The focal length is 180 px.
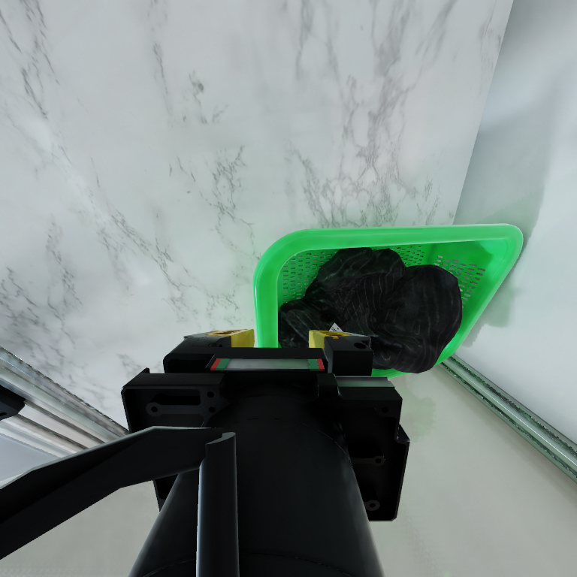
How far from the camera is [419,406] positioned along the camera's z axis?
0.361 metres

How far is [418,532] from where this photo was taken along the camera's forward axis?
24.3 centimetres

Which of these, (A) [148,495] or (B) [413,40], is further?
(A) [148,495]

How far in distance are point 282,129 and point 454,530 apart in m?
0.555

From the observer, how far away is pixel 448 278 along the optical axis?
26.4 centimetres

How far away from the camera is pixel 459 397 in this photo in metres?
0.360

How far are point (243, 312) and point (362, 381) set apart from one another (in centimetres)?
25.3

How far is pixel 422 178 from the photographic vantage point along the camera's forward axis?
269 millimetres

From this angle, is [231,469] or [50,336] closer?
[231,469]

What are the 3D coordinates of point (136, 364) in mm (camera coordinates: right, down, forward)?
(-250, 124, 292)

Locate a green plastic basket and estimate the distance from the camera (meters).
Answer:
(500, 246), 0.249 meters

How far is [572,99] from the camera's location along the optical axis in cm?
18.4

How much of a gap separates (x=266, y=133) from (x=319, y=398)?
0.254 m

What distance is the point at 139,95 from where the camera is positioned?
163 millimetres

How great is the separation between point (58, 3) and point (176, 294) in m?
0.253

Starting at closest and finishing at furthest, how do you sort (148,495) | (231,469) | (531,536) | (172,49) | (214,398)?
(231,469), (214,398), (172,49), (531,536), (148,495)

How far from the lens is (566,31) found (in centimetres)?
17.7

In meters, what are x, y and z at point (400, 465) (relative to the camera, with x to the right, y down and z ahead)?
(0.043, 0.068, 0.068)
